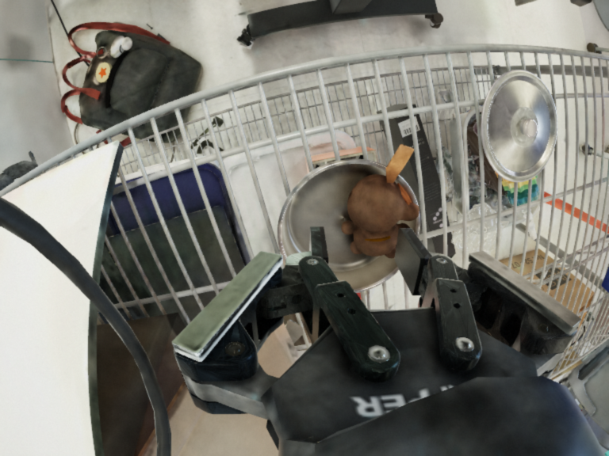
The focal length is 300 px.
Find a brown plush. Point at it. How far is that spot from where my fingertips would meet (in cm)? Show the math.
Where the fingertips would meet: at (359, 241), depth ≈ 17.1 cm
Brown plush: at (367, 208), depth ≈ 18.8 cm
Ahead = object depth − fingertip depth = 18.8 − 17.1 = 1.7 cm
Right of the fingertips ≈ 0.8 cm
Down from the fingertips ≈ -2.0 cm
Straight-line distance = √(ahead² + right² + down²) = √(1.7² + 0.8² + (-2.0)²) = 2.7 cm
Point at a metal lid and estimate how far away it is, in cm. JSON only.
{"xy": [522, 150], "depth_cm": 20.7}
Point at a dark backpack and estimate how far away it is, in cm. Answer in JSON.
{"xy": [122, 69], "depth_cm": 60.4}
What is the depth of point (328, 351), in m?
0.081
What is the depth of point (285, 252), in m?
0.199
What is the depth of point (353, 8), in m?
0.626
